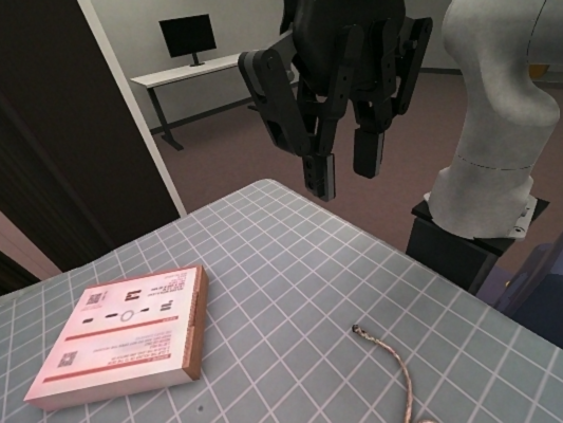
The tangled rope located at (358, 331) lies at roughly 0.369 m from the camera.
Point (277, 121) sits 0.139 m from the camera.
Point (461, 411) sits 0.293 m from the camera.
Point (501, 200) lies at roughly 0.432 m from the camera.
